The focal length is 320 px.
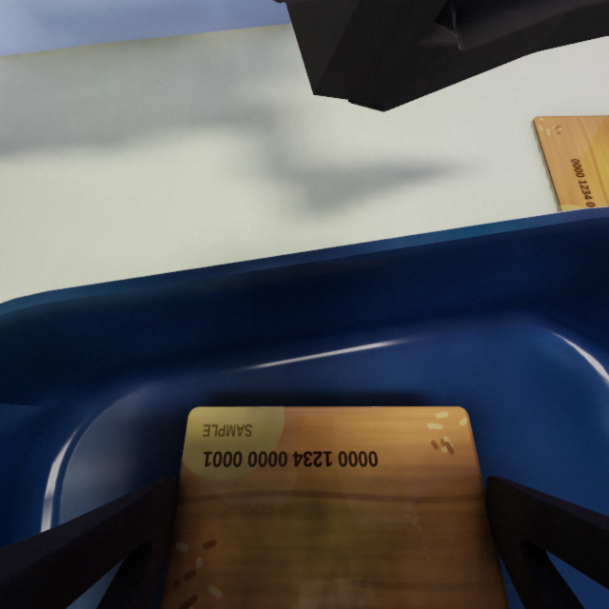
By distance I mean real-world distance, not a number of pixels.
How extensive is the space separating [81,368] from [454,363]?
143 millimetres

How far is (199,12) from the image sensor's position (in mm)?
193

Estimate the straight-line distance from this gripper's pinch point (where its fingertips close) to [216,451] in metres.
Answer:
0.035

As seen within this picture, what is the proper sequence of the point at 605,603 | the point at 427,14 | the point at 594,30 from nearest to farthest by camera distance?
1. the point at 427,14
2. the point at 594,30
3. the point at 605,603

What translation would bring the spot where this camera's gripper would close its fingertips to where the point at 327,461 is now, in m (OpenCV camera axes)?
(-0.001, -0.008, 0.005)

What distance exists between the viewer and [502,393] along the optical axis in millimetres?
128

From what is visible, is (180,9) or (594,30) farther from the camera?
(180,9)

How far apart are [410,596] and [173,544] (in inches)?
2.46

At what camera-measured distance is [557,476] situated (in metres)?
0.119

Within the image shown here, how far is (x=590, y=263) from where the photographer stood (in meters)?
0.105

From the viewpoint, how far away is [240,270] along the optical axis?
0.271 ft

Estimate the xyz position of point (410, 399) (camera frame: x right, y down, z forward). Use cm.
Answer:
(4.3, 3.8, 12.8)

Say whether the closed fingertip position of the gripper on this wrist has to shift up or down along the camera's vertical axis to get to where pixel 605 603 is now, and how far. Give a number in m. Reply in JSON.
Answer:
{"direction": "down", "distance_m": 0.046}

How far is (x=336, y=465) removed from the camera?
9.3 cm

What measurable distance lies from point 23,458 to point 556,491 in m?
0.192

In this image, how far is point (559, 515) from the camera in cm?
6.3

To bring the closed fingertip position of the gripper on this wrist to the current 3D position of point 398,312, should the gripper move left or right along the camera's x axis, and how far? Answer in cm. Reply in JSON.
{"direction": "right", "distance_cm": 2.9}

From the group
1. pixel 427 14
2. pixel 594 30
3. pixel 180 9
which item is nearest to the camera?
pixel 427 14

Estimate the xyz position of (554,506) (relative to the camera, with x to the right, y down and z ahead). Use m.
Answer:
(0.051, 0.041, 0.065)

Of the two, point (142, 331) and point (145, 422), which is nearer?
point (142, 331)

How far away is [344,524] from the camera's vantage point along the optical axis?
0.087 meters

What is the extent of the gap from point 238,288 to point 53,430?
99mm

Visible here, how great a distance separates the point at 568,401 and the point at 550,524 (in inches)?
3.25

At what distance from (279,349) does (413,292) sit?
0.189 ft

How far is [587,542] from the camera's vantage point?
5.7 centimetres

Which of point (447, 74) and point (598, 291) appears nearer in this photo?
point (447, 74)

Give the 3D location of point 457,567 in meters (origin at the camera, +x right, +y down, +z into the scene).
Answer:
(0.040, 0.068, 0.083)
